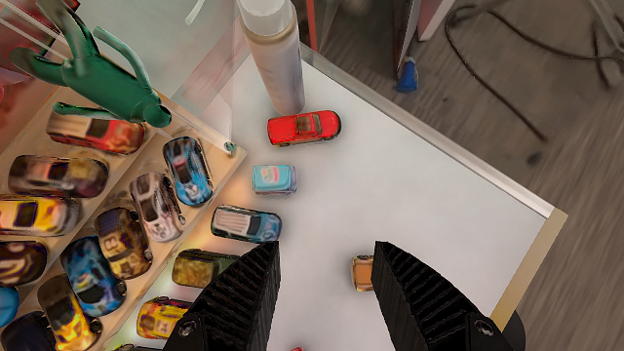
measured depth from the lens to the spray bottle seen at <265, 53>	0.140 m
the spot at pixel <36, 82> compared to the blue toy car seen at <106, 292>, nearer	the spot at pixel <36, 82>
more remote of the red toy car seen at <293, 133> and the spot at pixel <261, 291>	the red toy car seen at <293, 133>
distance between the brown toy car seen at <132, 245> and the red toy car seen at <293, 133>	0.174 m
